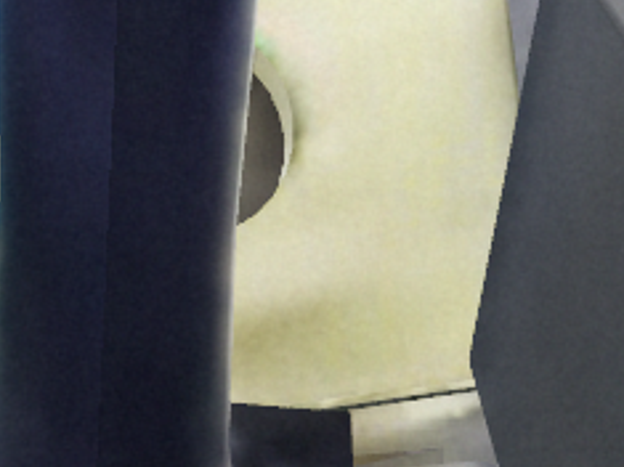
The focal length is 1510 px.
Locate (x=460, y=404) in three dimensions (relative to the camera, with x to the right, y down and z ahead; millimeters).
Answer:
(16, 18, 162)

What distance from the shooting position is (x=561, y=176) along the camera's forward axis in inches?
2.96

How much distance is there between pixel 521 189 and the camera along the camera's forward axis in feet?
0.27

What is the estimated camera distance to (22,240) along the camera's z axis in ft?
0.29

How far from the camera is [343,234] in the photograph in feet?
0.52

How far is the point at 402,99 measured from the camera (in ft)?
0.52

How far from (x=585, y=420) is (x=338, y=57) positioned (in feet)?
0.31

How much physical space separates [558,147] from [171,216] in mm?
22

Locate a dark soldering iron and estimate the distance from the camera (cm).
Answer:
[123, 253], 8.5 cm

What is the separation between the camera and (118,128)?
8.0 centimetres

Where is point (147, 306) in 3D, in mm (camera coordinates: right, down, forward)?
(-10, 4, 88)

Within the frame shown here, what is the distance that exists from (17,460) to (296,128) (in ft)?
0.22

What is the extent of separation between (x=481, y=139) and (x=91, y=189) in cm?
8.1

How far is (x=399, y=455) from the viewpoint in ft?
0.53

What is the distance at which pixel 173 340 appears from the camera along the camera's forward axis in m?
0.09
